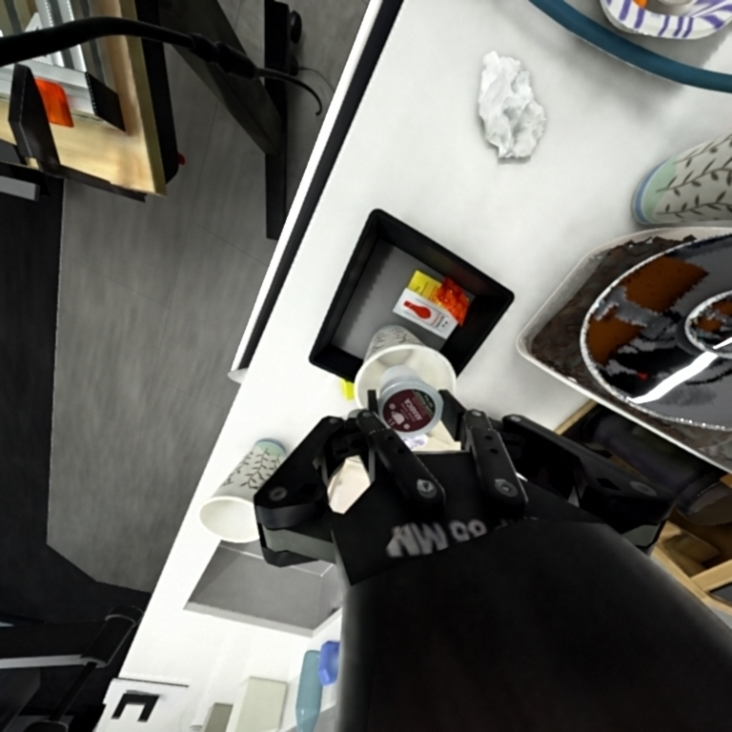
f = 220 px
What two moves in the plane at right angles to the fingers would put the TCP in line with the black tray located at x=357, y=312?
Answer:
4.0 centimetres left, 6.1 centimetres up
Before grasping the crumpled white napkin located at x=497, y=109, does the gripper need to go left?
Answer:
no
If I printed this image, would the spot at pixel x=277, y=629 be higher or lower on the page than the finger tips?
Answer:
lower
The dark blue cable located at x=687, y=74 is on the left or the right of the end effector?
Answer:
right
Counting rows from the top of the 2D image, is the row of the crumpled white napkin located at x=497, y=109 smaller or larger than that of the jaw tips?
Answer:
smaller
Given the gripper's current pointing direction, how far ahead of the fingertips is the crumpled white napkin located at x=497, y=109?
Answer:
9.7 centimetres
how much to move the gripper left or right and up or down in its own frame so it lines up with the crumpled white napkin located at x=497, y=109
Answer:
8.8 centimetres right, 24.1 centimetres up
